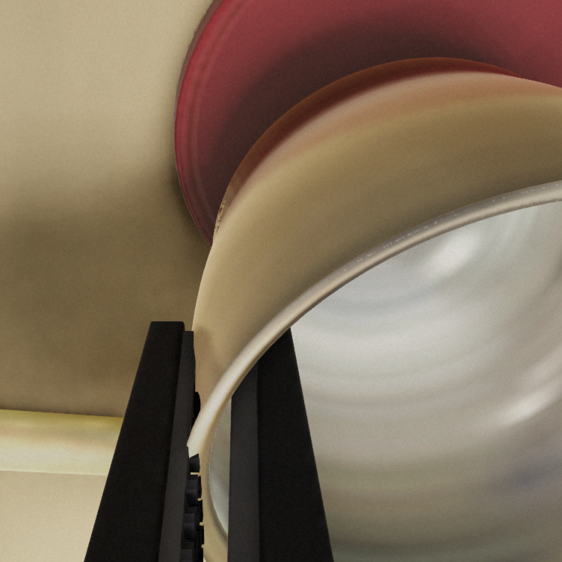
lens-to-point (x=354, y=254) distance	6.8 cm.
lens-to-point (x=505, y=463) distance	13.0 cm.
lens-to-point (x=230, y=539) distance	6.7 cm.
